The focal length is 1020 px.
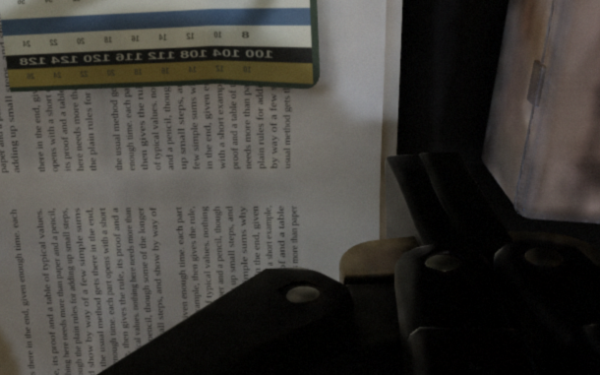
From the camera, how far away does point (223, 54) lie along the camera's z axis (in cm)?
31.0

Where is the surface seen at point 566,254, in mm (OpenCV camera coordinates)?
(33, 8, 130)

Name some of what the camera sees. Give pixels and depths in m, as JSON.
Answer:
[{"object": "small rectangular box", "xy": [542, 153], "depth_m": 0.291}]

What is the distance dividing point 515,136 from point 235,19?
0.296ft

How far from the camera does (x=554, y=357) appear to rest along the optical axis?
11.5 cm

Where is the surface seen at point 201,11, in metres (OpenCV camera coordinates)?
(-0.030, -0.054, 0.306)

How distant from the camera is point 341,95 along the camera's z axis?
317 millimetres

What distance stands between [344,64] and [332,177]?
38 millimetres

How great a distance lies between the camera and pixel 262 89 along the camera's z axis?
0.316 m

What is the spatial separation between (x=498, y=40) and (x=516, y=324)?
211 millimetres

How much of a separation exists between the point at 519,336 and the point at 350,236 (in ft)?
0.757

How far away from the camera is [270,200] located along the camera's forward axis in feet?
1.089

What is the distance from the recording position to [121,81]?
313 millimetres

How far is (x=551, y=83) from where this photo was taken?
0.284 metres

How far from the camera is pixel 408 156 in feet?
0.553
